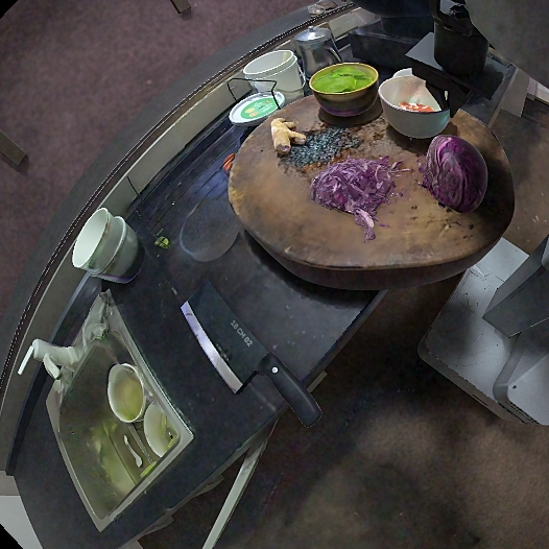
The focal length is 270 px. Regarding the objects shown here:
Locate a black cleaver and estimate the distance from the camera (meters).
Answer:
(225, 329), 0.389 meters

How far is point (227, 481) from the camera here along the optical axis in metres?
0.96

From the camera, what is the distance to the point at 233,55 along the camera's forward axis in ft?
2.15

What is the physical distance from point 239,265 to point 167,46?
2.835ft

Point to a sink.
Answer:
(88, 443)

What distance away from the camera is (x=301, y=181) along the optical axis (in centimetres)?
35.2

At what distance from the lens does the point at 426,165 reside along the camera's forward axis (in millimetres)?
269

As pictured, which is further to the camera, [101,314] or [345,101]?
[101,314]

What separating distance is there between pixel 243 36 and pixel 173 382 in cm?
118.8

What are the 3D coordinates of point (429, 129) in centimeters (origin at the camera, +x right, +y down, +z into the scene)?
(19.8, -18.9, 27.2)

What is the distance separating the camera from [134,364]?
61.6 centimetres

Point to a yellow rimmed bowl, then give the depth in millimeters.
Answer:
[337, 104], 345 millimeters

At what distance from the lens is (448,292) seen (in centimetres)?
93.5

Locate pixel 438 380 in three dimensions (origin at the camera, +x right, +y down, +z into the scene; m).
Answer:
(0.614, 0.407, 0.826)

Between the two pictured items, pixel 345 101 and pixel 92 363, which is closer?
pixel 345 101

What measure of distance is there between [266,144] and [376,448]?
3.425 feet

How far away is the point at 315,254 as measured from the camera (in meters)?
0.30

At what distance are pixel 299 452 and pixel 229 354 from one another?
2.730 ft

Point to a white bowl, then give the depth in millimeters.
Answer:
(405, 125), 283 millimeters

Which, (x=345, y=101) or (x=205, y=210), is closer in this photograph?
(x=345, y=101)

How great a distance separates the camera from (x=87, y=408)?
0.56 metres
